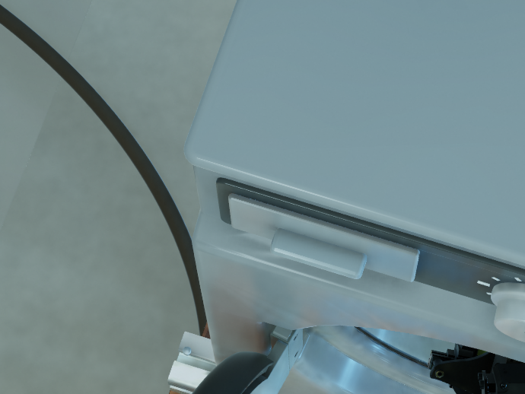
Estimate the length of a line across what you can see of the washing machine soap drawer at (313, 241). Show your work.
Physical span ≈ 10.1 cm
Edges: (230, 216), (415, 273)
Span in the image = √((415 − 230)² + (273 − 216)²) = 194 px
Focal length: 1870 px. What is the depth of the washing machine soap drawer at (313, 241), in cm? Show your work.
Depth = focal length × physical span / span in the image = 1870 × 10.1 / 194 = 97.4 cm
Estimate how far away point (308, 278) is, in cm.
101.7
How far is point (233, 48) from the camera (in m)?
0.950
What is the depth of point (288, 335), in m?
1.137
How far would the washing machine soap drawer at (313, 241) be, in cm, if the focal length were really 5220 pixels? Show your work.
Depth = focal length × physical span / span in the image = 5220 × 10.1 / 194 = 271.8 cm
